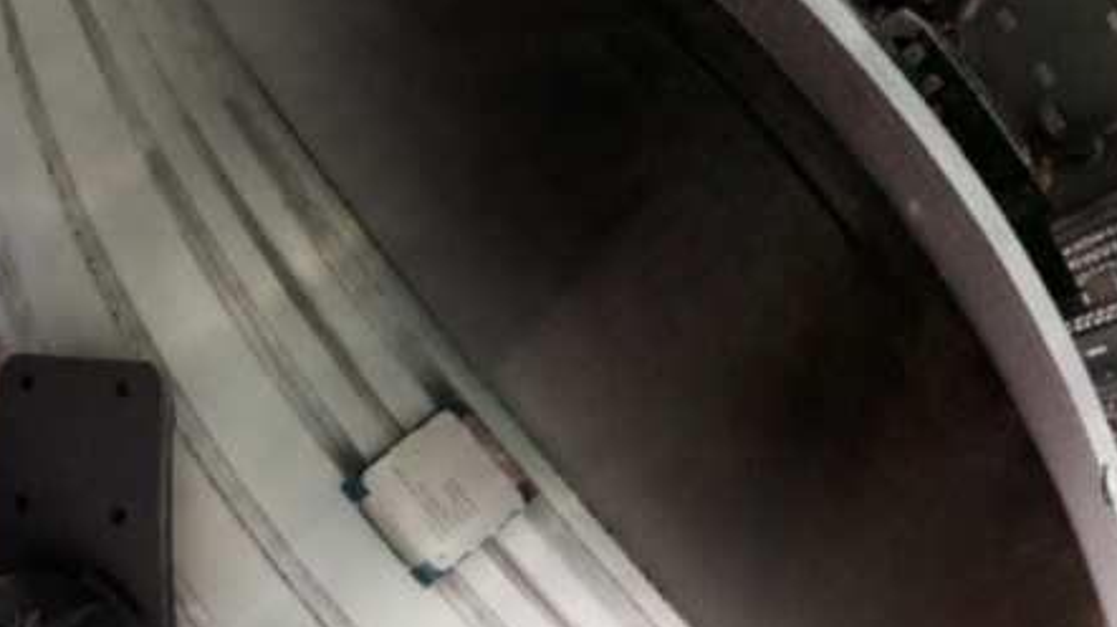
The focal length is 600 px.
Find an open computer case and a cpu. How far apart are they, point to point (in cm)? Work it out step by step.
Open computer case: pixel (539, 150), depth ~ 8.5 cm
Cpu: pixel (435, 471), depth ~ 19.1 cm
Difference across the image ~ 8.3 cm
Depth difference = 19.1 - 8.5 = 10.6 cm
Straight-line distance = sqrt(difference across the image**2 + depth difference**2) = sqrt(8.3**2 + 10.6**2) = 13.5 cm
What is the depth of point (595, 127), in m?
0.071
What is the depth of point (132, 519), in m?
0.147
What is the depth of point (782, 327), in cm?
6.5
